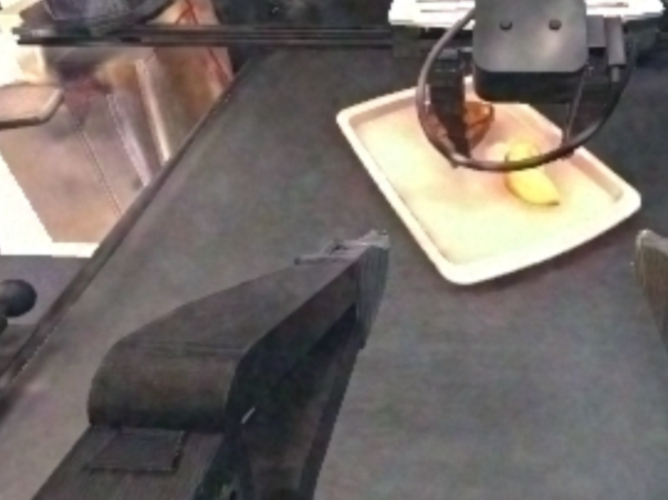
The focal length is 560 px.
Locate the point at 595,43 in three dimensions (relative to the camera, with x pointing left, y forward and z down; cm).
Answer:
(-10.5, 19.8, -8.3)

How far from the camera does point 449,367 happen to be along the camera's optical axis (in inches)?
11.58

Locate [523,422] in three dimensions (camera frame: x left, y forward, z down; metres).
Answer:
(-0.092, 0.267, 0.078)

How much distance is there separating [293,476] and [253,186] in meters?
0.328

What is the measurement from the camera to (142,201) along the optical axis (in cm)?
43.6

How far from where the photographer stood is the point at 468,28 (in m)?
0.272

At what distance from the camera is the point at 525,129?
1.384 ft

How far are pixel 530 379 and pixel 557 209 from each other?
0.128 metres

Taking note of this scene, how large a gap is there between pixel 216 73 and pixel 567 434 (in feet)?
3.579

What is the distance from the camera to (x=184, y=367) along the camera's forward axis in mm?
86

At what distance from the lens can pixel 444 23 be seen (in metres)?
0.276

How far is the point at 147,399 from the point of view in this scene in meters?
0.086

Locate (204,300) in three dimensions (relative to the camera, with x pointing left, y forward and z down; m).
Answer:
(0.020, 0.107, 0.007)

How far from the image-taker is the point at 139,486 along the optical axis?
8.0 centimetres

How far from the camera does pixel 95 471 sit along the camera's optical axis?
8.3 cm
